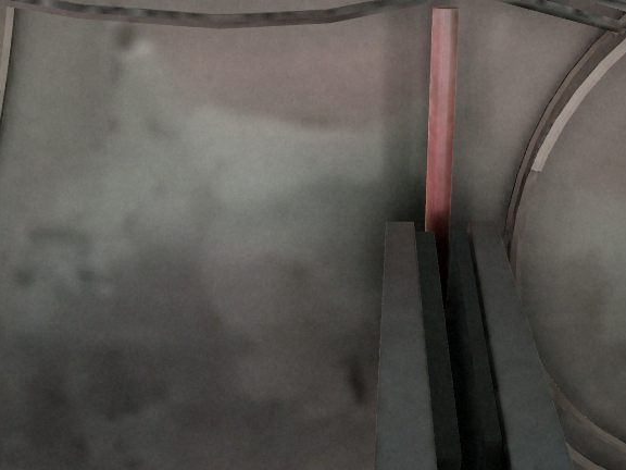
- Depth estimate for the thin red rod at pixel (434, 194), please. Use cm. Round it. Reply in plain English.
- In camera coordinates, the thin red rod at pixel (434, 194) has a depth of 13 centimetres.
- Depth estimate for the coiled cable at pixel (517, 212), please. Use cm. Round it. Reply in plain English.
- In camera coordinates, the coiled cable at pixel (517, 212) has a depth of 14 centimetres.
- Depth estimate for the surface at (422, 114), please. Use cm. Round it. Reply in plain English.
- In camera coordinates, the surface at (422, 114) has a depth of 14 centimetres.
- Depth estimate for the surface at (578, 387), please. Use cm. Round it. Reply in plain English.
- In camera coordinates, the surface at (578, 387) has a depth of 16 centimetres.
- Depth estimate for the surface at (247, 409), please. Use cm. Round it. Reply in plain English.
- In camera coordinates, the surface at (247, 409) has a depth of 16 centimetres.
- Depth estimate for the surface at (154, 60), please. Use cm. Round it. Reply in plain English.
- In camera coordinates, the surface at (154, 60) has a depth of 14 centimetres.
